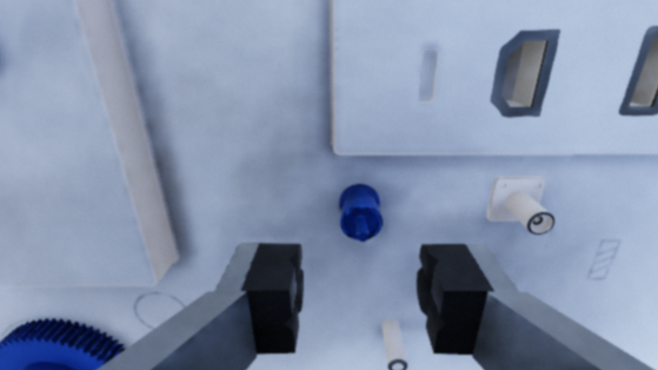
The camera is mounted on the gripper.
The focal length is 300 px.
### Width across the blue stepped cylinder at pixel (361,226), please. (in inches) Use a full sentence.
To fit around the blue stepped cylinder at pixel (361,226), the fingers should spread 0.5 inches.

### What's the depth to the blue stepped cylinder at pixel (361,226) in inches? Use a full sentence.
Relative to the camera, the blue stepped cylinder at pixel (361,226) sits at a depth of 3.7 inches.

